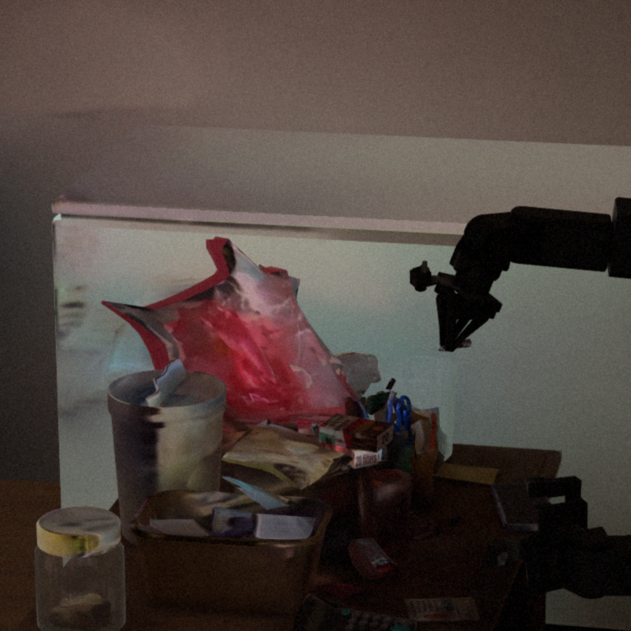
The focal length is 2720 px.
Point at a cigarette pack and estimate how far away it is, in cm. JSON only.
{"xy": [368, 431], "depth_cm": 376.4}
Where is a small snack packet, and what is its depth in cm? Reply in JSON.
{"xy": [361, 554], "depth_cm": 371.5}
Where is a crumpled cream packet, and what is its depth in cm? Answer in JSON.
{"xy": [277, 447], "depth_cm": 378.2}
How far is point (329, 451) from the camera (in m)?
3.76
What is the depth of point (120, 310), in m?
3.98
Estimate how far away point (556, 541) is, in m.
3.36
